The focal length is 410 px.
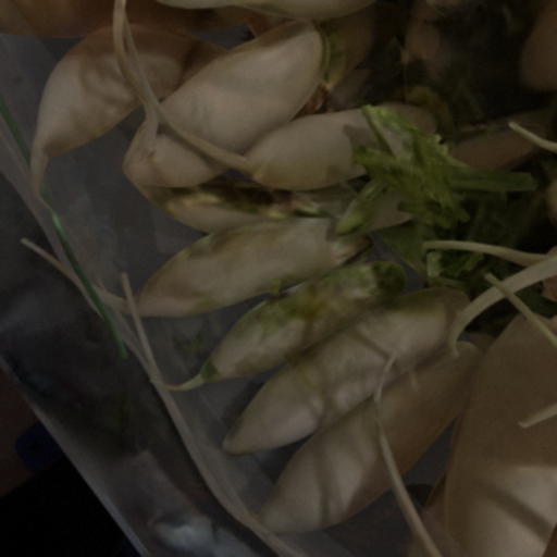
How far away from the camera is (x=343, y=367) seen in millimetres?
249

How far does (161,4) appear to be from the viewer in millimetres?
247

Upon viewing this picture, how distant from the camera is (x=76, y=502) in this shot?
59.3 cm

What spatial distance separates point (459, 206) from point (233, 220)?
0.444 ft

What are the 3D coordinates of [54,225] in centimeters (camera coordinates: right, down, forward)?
(-11.5, -2.7, 21.1)

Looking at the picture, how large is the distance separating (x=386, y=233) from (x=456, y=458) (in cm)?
15.8

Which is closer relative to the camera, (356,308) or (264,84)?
(264,84)

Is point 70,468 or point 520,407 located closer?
point 520,407

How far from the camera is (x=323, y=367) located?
0.250 meters

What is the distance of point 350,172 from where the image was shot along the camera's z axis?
263 millimetres

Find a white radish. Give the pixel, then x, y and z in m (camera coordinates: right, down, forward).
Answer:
(318, 161), at (0.023, -0.068, 0.239)

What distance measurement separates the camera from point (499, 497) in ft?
0.564

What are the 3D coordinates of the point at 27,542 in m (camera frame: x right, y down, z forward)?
(-0.290, 0.305, 0.475)

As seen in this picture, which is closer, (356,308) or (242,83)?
(242,83)

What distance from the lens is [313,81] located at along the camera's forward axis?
25.3 cm

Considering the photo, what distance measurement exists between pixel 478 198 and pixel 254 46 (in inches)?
7.07

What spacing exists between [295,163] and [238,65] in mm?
61

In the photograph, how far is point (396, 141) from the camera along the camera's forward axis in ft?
0.899
